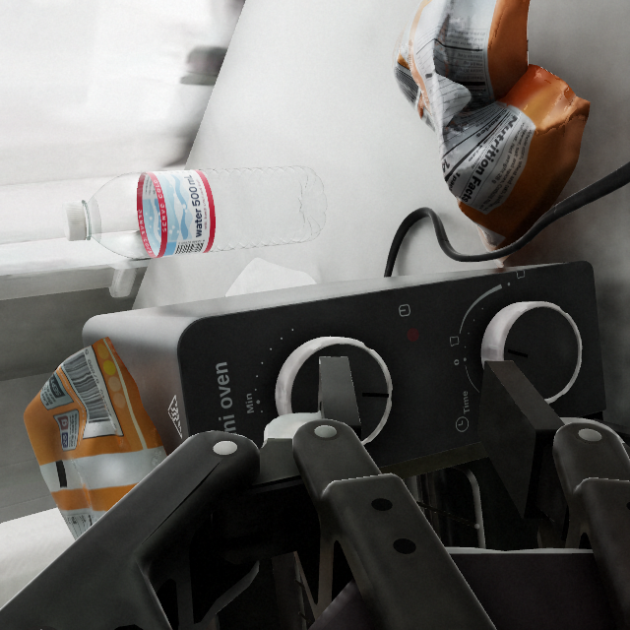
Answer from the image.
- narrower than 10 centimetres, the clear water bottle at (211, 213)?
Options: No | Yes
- Yes
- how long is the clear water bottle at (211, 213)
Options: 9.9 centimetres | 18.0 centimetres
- 18.0 centimetres
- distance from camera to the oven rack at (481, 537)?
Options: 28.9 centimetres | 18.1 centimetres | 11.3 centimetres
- 28.9 centimetres
